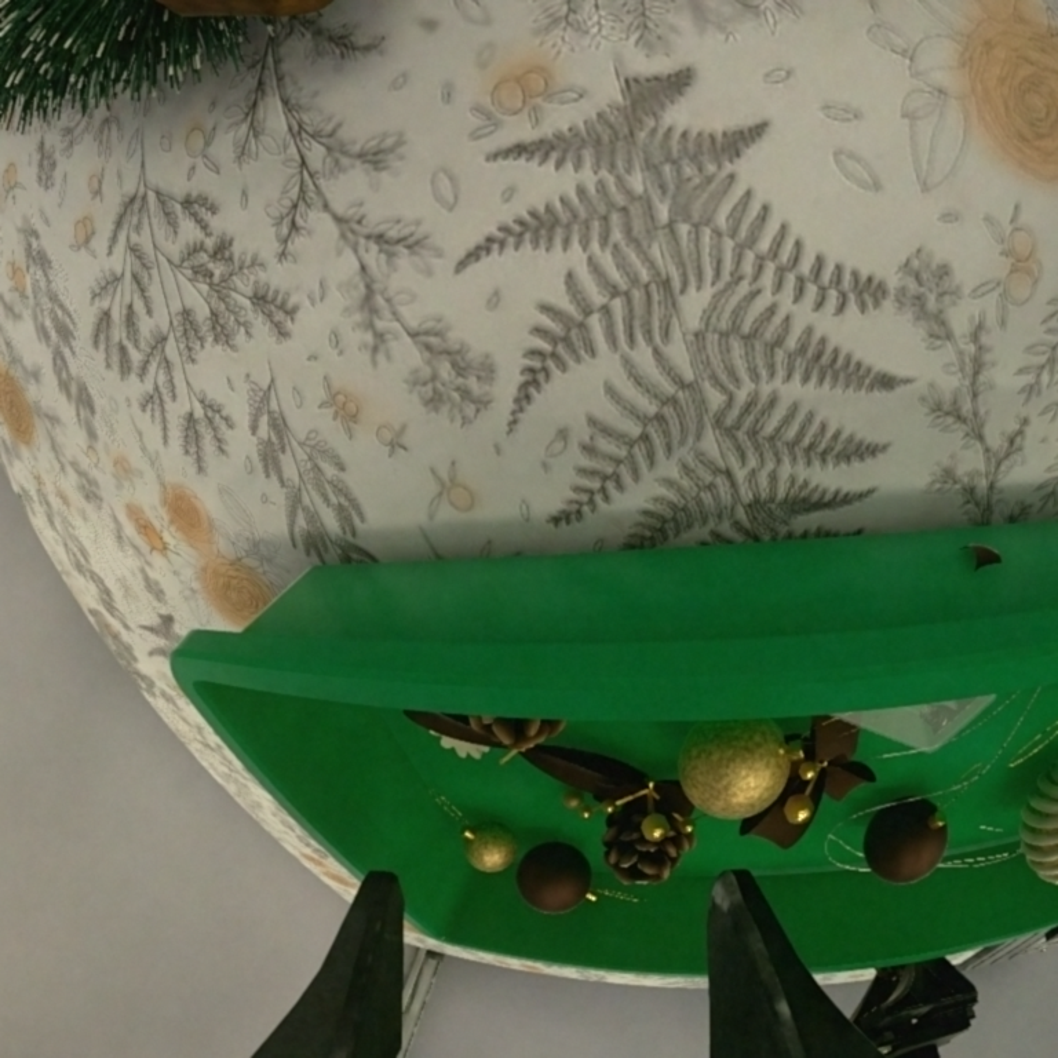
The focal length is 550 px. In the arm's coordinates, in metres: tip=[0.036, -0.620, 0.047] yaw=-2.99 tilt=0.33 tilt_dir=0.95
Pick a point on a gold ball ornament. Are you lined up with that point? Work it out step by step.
Gold ball ornament: pixel (741, 769)
Spot straight below the gripper: (614, 632)
Offset right in the image ≈ 0.044 m
Offset up in the image ≈ -0.021 m
Image right, in the arm's axes = (cos(yaw), sin(yaw)) = (cos(-2.99), sin(-2.99)) = (-0.989, -0.151)
Image up, in the arm's axes = (-sin(yaw), cos(yaw)) = (0.151, -0.989)
Move = offset right × image right + offset up × image up = 0.044 × (-0.989, -0.151) + (-0.021) × (0.151, -0.989) = (-0.047, 0.014) m
Target = tip + move = (0.036, -0.620) + (-0.047, 0.014) = (-0.011, -0.606) m
Length of the move = √((-0.047)² + 0.014²) = 0.049 m
Lined up (within 0.02 m)? 0.049 ≥ 0.02, so no
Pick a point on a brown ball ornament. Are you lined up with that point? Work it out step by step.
Brown ball ornament: pixel (916, 834)
Spot straight below the gripper: (614, 632)
Offset right in the image ≈ 0.138 m
Offset up in the image ≈ -0.071 m
Image right, in the arm's axes = (cos(yaw), sin(yaw)) = (cos(-2.99), sin(-2.99)) = (-0.989, -0.151)
Image up, in the arm's axes = (-sin(yaw), cos(yaw)) = (0.151, -0.989)
Move = offset right × image right + offset up × image up = 0.138 × (-0.989, -0.151) + (-0.071) × (0.151, -0.989) = (-0.147, 0.049) m
Target = tip + move = (0.036, -0.620) + (-0.147, 0.049) = (-0.111, -0.571) m
Length of the move = √((-0.147)² + 0.049²) = 0.155 m
Lined up (within 0.02 m)? 0.155 ≥ 0.02, so no
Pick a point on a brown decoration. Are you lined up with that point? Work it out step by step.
Brown decoration: pixel (653, 828)
Spot straight below the gripper: (614, 632)
Offset right in the image ≈ 0.026 m
Offset up in the image ≈ -0.069 m
Image right, in the arm's axes = (cos(yaw), sin(yaw)) = (cos(-2.99), sin(-2.99)) = (-0.989, -0.151)
Image up, in the arm's axes = (-sin(yaw), cos(yaw)) = (0.151, -0.989)
Move = offset right × image right + offset up × image up = 0.026 × (-0.989, -0.151) + (-0.069) × (0.151, -0.989) = (-0.036, 0.064) m
Target = tip + move = (0.036, -0.620) + (-0.036, 0.064) = (0.000, -0.556) m
Length of the move = √((-0.036)² + 0.064²) = 0.073 m
Lined up (within 0.02 m)? 0.073 ≥ 0.02, so no
